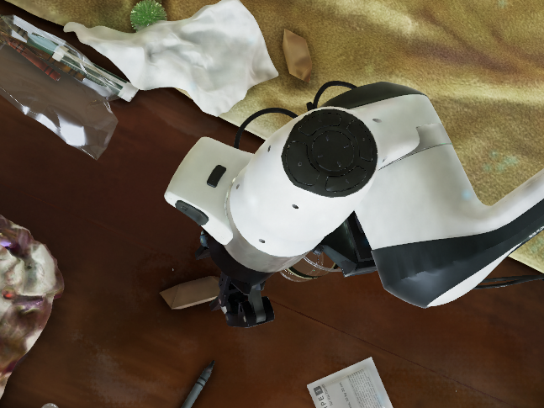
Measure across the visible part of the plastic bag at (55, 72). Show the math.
Real span ≈ 8.7 cm
Endpoints: (26, 115), (73, 47)
Apparent span = √((73 − 26)² + (115 − 47)²) = 83 px
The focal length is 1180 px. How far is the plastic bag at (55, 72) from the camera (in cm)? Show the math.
Distance from the camera = focal length × real span ÷ apparent span = 1180 × 8.7 ÷ 83 = 123.7 cm
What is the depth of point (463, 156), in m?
1.392
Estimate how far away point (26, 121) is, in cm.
120.5
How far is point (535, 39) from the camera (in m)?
1.508
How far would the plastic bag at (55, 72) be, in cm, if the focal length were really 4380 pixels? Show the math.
Distance from the camera = focal length × real span ÷ apparent span = 4380 × 8.7 ÷ 83 = 459.1 cm
